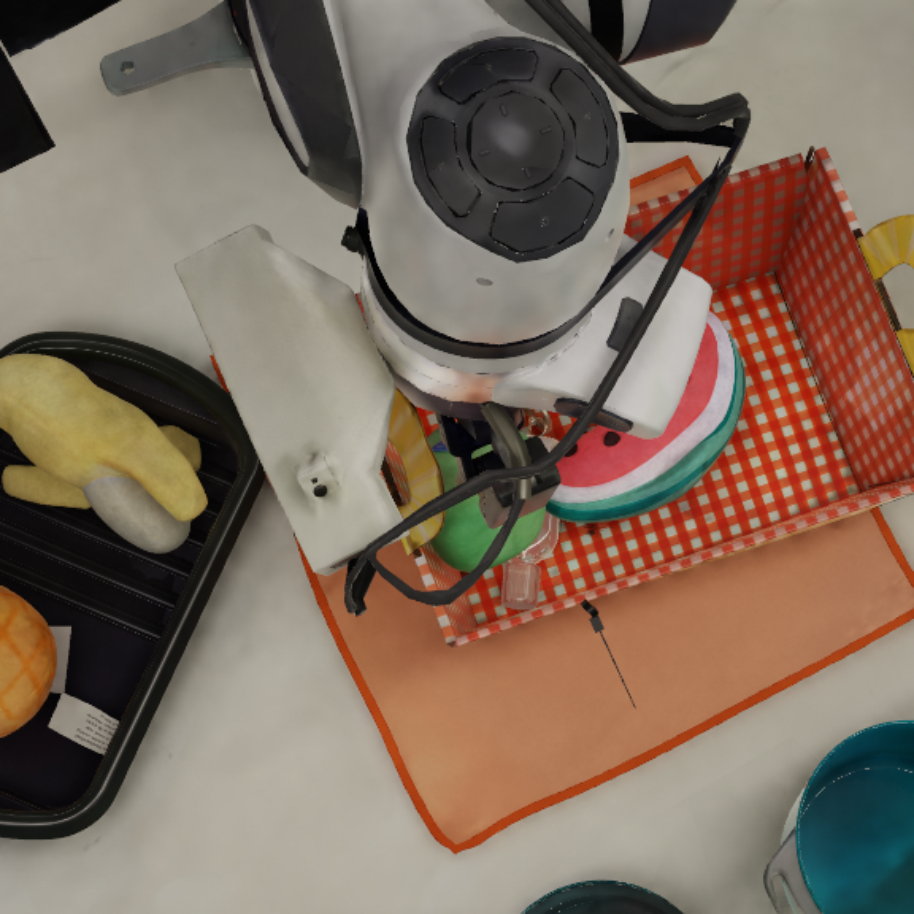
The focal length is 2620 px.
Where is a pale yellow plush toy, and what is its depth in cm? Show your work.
Location: (143, 480)
Edge pixels: (67, 507), (113, 395)
Apparent span = sqrt((113 - 67)**2 + (507 - 395)**2) = 121 px
True span ~ 6.3 cm
Distance = focal length * true span / apparent span = 2620 * 6.3 / 121 = 136.4 cm
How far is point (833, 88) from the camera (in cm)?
140.5
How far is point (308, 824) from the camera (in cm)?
129.2
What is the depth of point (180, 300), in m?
1.37
